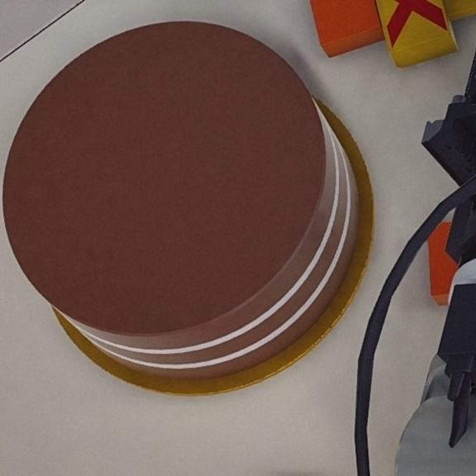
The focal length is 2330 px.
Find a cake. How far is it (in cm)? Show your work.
Pixel: (195, 200)
Endpoints: (59, 71), (313, 347)
Span in pixels = √((313 - 59)² + (347 - 71)²) = 375 px
Real span ≈ 15.9 cm
Distance from the camera = focal length × real span / span in pixels = 2330 × 15.9 / 375 = 98.8 cm
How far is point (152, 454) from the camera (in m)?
0.994
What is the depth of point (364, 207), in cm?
100.0
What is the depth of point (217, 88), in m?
0.967
